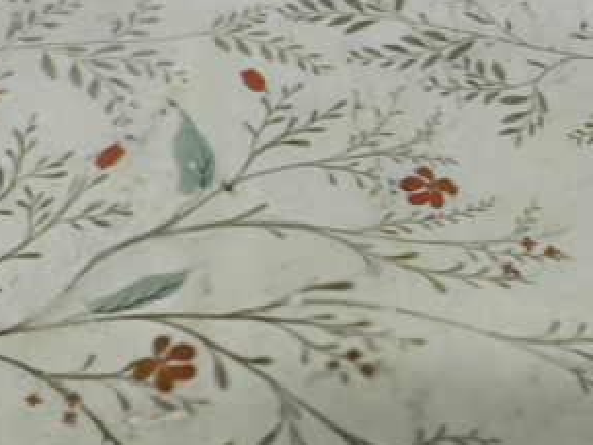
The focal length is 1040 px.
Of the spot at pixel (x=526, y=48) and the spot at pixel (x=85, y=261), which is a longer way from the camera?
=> The spot at pixel (x=526, y=48).
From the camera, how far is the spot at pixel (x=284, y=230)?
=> 29.4 centimeters.
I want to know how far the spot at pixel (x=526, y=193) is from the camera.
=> 30.2 centimeters.
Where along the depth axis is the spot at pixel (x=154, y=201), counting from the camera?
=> 29.8 centimeters.
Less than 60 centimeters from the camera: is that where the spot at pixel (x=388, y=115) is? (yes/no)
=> Yes.
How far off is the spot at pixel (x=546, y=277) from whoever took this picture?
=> 28.8 centimeters.
